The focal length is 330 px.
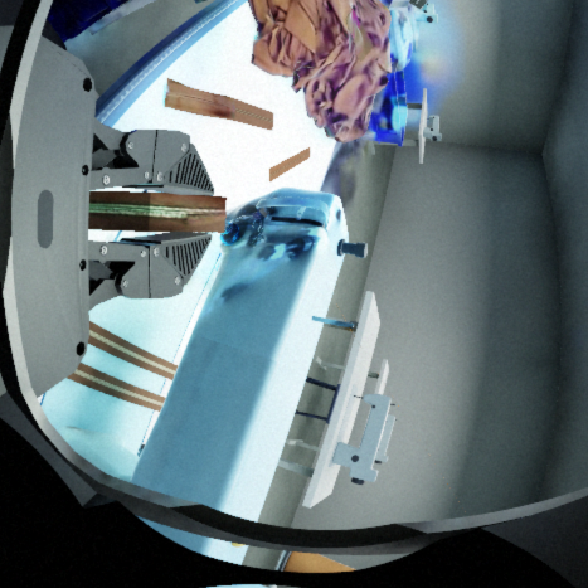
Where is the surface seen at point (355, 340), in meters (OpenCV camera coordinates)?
(0.320, 0.247, 1.713)

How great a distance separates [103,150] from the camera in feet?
0.325

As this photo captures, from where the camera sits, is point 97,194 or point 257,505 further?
point 257,505

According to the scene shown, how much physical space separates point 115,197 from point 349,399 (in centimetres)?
168.6

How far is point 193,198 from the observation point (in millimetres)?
208

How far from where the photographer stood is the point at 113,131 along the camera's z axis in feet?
0.322

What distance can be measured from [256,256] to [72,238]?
0.763 feet

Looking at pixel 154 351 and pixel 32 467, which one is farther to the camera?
pixel 154 351

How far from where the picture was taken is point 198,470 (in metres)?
0.232

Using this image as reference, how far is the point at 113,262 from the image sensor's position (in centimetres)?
12.5

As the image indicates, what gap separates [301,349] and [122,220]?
0.186 metres

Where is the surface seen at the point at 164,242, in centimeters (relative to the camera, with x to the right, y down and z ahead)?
(-6.1, -2.3, 14.7)

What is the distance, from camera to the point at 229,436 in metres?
0.239

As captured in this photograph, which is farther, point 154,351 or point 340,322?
point 154,351

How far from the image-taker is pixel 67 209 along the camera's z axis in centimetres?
6.6

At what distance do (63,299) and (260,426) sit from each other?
207 mm

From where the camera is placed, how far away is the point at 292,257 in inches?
11.26

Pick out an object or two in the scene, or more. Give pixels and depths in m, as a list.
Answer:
- brown zipper strip [218, 103]: 0.412 m
- crumpled brown fabric [321, 107]: 0.690 m
